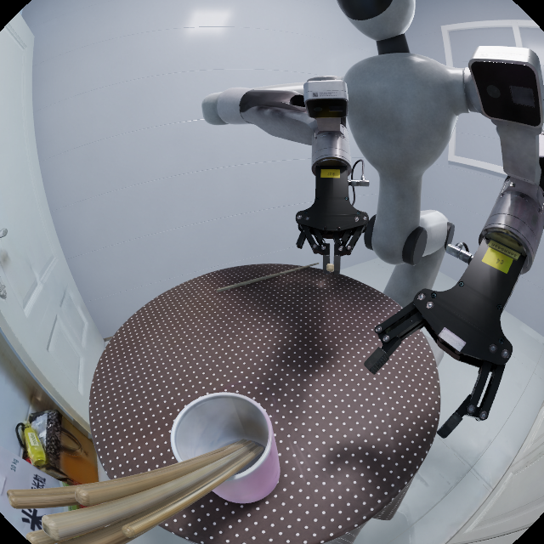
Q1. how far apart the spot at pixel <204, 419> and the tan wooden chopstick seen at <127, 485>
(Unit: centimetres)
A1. Approximately 16.2 cm.

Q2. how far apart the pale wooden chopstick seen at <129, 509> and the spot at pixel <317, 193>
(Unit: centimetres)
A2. Approximately 33.0 cm.

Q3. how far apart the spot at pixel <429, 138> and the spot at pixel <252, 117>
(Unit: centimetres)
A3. Approximately 34.9 cm.

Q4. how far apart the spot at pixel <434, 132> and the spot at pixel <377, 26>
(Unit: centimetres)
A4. Approximately 25.8 cm.

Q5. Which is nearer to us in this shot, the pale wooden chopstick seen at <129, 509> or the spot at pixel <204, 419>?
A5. The pale wooden chopstick seen at <129, 509>.

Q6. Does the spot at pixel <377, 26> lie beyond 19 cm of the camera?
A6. Yes.

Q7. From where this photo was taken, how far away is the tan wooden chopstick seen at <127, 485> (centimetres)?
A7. Approximately 5.5 cm.

